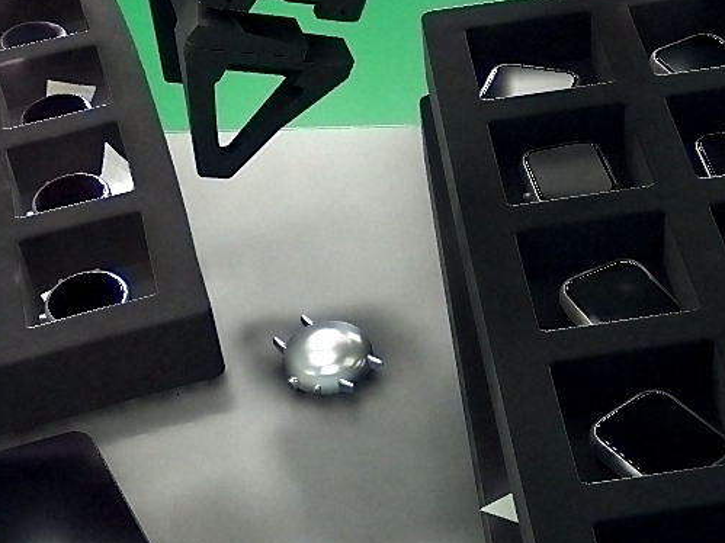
i need the depth for the surface at (640, 479)
I need it in cm.
51.1 centimeters
Can you measure the surface at (29, 193) to the surface at (125, 251) (cm)?
8.6 centimeters
Report the depth value at the surface at (29, 399). I need it in cm.
64.8 centimeters
Distance between the surface at (29, 399) and the surface at (249, 540) please
I need it in cm.
12.2 centimeters
